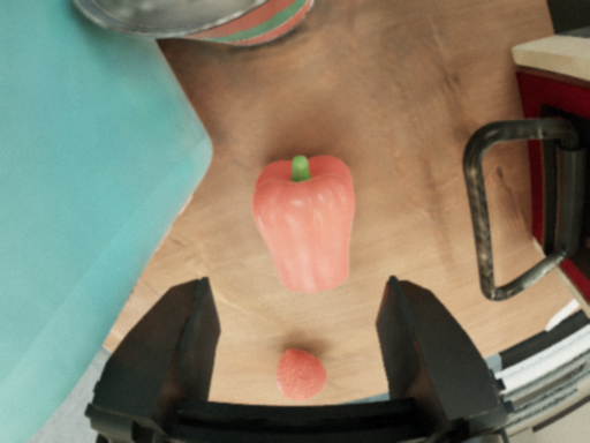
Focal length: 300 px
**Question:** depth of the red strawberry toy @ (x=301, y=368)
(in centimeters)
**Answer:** 19.8 cm

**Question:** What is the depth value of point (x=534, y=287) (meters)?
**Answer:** 0.191 m

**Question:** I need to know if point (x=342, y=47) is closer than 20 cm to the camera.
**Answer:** yes

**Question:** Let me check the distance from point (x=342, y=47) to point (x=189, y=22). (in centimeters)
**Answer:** 8.6 cm

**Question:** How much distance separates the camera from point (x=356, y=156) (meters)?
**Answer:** 0.143 m

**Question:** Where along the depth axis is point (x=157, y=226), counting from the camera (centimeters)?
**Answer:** 6.2 cm

